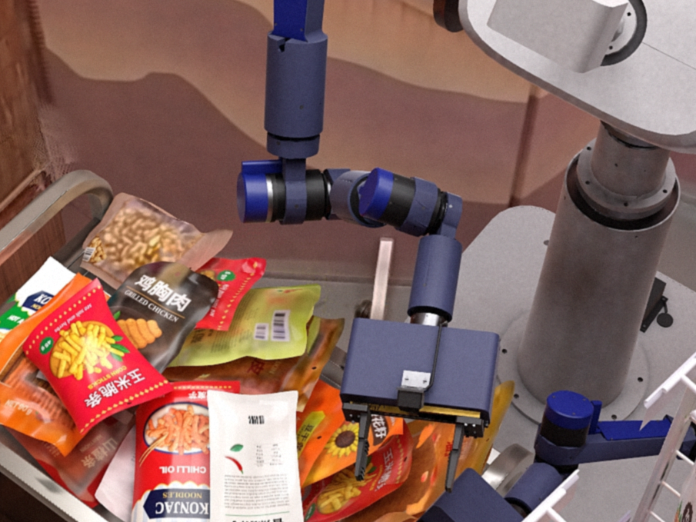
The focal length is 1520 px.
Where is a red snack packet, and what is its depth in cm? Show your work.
Pixel: (102, 365)
Edges: (53, 390), (128, 338)
Apparent span = sqrt((128 - 53)^2 + (390 - 338)^2) = 91 px
True span: about 11.8 cm
Distance from the camera = focal length * true span / apparent span = 1520 * 11.8 / 91 = 197.1 cm
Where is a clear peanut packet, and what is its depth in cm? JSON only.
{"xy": [137, 239], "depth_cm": 217.5}
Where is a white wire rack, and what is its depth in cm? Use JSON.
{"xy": [694, 376], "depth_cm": 124.3}
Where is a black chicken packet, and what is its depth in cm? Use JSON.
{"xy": [150, 290], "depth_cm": 208.2}
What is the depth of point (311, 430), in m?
2.036
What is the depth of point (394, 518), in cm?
185.7
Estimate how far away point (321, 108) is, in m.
1.857
